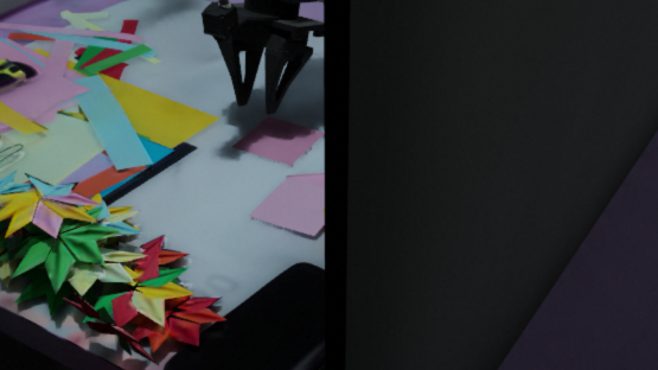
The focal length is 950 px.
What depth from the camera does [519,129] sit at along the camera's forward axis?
0.599 metres

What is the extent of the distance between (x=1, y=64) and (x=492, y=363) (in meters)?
0.676

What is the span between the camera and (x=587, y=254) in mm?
845

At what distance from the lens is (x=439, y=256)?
54.0cm

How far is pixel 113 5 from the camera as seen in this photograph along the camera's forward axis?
4.241 feet

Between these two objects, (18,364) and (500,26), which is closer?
(500,26)

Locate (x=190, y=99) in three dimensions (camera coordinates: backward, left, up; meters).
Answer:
(-1.078, 0.157, 0.098)

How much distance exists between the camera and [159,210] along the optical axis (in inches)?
35.46

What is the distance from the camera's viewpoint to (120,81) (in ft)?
3.620

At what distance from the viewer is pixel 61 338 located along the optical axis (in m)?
0.762

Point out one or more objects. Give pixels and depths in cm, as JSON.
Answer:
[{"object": "large pink paper sheets", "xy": [45, 88], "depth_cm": 107.8}, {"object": "pink paper square", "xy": [293, 145], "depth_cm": 99.2}, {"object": "multicoloured star", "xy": [116, 273], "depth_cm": 77.9}]

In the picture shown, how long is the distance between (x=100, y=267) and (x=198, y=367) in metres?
0.130

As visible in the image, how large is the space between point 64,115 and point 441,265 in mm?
610

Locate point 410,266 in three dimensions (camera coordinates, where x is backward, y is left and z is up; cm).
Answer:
(-50.5, -4.4, -4.3)

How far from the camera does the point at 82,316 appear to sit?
0.780m

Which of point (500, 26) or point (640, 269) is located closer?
point (500, 26)

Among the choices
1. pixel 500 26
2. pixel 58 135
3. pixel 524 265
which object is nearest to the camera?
pixel 500 26

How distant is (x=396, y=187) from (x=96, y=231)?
0.414 m
